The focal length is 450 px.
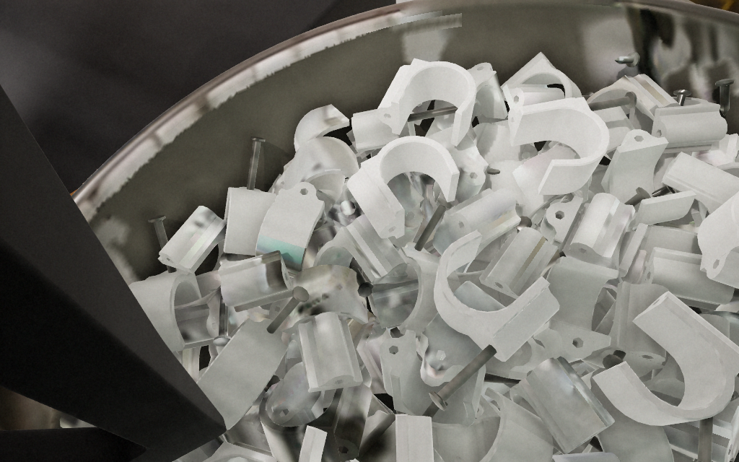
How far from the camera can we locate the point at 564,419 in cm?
8.9

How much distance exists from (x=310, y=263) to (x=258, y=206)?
20mm

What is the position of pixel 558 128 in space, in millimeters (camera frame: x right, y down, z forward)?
(46, -25, 111)

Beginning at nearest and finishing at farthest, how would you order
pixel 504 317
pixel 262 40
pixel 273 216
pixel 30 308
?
pixel 30 308 < pixel 504 317 < pixel 273 216 < pixel 262 40

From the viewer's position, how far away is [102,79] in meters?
0.283

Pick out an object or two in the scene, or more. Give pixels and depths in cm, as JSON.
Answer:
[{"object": "white plastic clip", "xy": [697, 353], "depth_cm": 8.3}]

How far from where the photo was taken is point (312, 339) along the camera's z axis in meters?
0.100

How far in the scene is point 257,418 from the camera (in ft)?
0.348

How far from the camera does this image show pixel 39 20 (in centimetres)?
31.4

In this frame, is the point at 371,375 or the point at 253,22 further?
the point at 253,22

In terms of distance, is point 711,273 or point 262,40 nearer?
point 711,273

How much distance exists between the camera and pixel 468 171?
4.62 inches

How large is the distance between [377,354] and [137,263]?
0.065 meters

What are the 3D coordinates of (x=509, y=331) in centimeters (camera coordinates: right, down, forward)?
(2.6, 1.9, 8.5)

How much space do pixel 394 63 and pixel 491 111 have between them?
33 millimetres

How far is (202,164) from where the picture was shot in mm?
123

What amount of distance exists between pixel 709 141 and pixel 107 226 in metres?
0.155

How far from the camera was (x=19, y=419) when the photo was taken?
0.094 m
